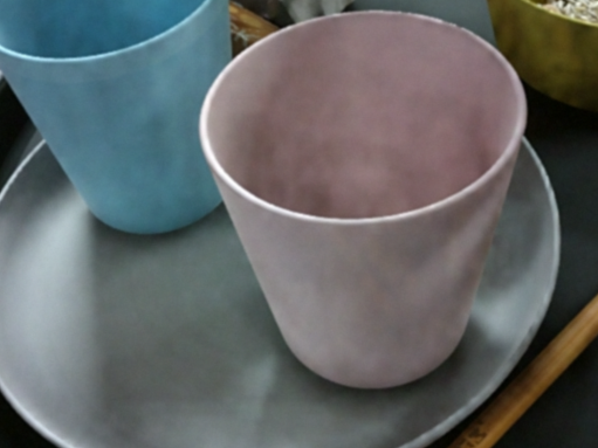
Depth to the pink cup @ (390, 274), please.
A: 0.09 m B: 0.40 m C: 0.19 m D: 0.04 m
C: 0.19 m
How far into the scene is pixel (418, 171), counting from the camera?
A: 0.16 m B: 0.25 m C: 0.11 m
B: 0.25 m
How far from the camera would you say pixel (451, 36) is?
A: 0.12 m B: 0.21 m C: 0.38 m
B: 0.21 m
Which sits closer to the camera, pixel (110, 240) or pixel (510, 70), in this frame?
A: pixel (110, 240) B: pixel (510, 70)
B: pixel (510, 70)
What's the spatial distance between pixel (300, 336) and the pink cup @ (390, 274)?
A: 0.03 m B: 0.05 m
B: 0.05 m
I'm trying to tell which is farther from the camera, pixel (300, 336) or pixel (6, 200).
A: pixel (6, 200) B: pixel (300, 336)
A: pixel (6, 200)
